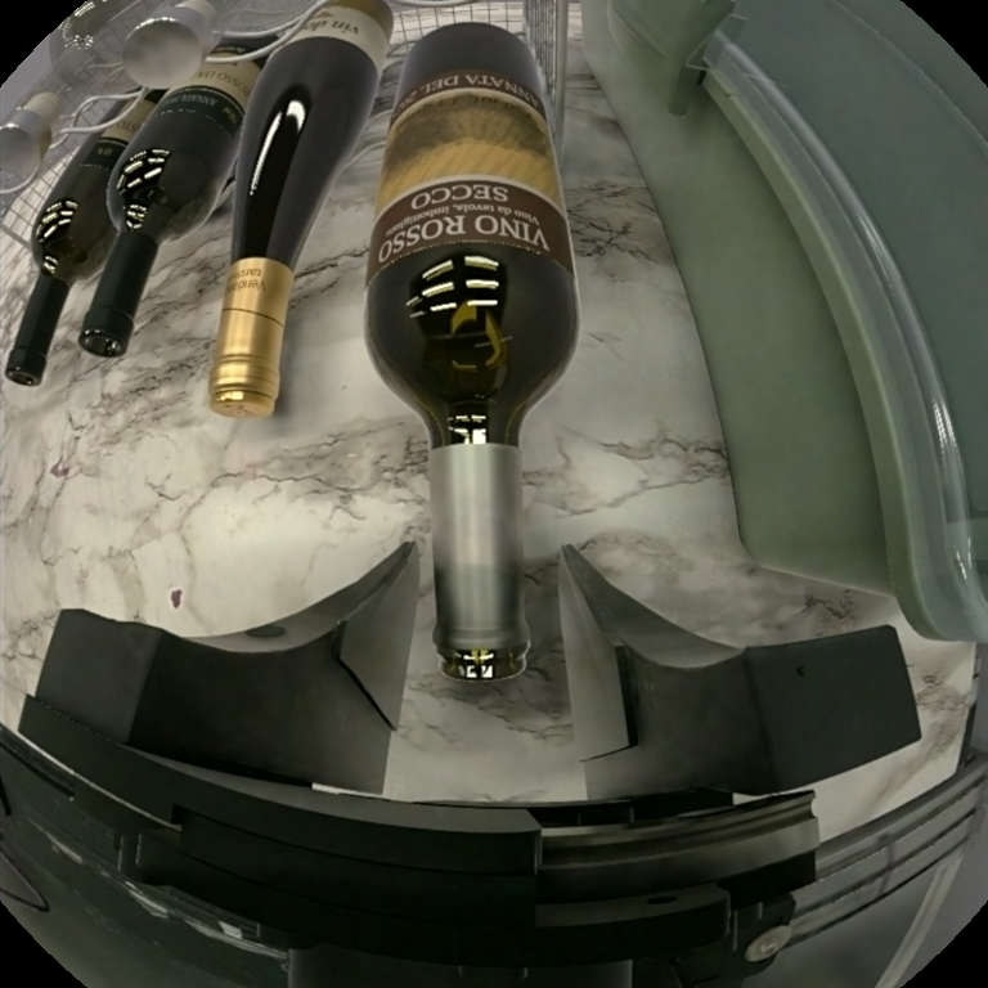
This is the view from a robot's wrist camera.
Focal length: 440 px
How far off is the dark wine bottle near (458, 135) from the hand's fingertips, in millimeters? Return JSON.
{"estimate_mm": 136}

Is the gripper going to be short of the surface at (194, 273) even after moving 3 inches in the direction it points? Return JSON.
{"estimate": true}

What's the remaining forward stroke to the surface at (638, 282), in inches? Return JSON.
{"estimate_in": 4.6}

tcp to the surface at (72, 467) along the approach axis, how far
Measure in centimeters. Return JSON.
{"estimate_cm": 4.6}

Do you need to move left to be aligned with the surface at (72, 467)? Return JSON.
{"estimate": true}

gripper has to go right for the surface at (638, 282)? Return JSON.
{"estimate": true}

